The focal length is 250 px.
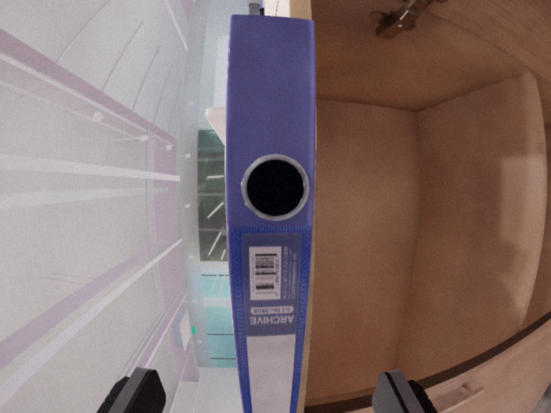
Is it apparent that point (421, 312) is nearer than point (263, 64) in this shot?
No

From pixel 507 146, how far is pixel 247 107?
474 mm

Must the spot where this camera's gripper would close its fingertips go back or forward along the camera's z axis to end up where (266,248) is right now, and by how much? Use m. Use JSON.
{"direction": "forward", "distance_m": 0.029}

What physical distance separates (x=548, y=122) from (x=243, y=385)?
0.90m

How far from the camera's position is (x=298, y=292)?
117 millimetres

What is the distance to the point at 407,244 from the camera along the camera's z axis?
60.8 cm

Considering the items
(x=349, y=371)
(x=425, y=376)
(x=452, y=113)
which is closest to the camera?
(x=452, y=113)

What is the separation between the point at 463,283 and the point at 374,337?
31.8 centimetres

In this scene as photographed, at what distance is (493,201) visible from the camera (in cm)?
35.2

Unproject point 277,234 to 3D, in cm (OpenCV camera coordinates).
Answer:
(0.1, 1.2, 11.0)

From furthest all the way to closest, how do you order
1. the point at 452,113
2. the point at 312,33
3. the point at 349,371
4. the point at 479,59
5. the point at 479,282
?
the point at 349,371 > the point at 452,113 > the point at 479,282 > the point at 479,59 > the point at 312,33

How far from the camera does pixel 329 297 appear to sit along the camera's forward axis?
1.965 feet

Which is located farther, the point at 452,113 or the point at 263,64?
the point at 452,113

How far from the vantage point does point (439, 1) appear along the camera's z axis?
16.0 cm

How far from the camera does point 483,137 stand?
1.193 ft

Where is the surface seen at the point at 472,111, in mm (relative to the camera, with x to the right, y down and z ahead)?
(401, -194, 384)

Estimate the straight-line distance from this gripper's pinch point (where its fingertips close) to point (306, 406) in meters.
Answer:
0.19

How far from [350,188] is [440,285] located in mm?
328

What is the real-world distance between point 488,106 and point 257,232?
51.4 centimetres

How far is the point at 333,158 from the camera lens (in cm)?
56.9

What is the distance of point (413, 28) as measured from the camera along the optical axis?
0.23 m

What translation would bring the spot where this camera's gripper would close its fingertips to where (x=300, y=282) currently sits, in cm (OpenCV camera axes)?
(1.5, -3.4, 3.4)

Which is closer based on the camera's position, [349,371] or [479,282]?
[479,282]

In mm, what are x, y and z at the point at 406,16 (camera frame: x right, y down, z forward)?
(137, -200, 189)

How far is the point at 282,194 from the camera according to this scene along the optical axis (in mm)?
107

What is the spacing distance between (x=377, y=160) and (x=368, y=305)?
1.239 feet

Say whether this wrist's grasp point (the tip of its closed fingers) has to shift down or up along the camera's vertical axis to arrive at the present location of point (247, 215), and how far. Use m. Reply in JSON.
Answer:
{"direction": "up", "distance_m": 0.066}
